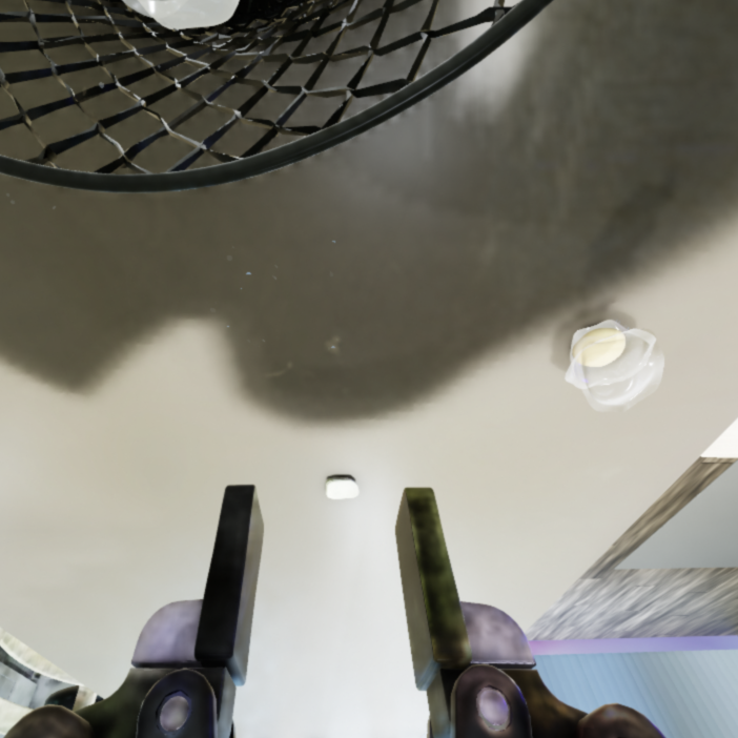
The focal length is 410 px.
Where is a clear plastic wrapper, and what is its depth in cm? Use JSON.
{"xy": [607, 363], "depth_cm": 18.8}
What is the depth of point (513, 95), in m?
0.145
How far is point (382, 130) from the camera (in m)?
0.151
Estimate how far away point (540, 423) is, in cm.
26.2
